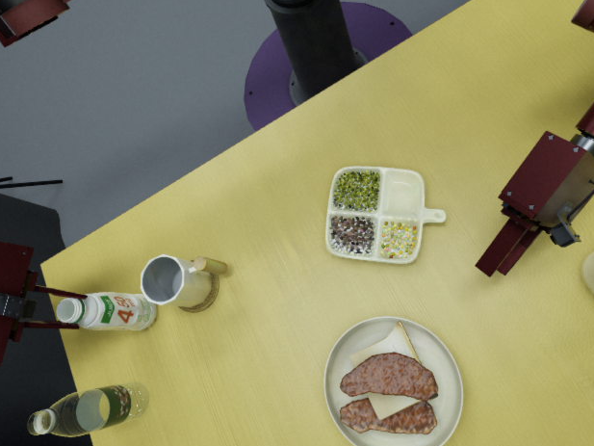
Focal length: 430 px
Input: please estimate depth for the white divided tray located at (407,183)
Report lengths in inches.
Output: 29.7
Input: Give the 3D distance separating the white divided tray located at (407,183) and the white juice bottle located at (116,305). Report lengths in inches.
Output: 20.9
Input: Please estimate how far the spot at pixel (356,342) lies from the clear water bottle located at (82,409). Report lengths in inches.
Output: 16.8
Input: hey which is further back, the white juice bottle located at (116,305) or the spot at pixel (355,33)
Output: spot at pixel (355,33)
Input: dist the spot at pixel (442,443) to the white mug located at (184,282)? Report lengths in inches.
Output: 18.0
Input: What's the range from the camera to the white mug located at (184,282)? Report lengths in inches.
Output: 27.7
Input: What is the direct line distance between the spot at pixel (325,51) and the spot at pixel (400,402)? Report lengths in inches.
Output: 31.3
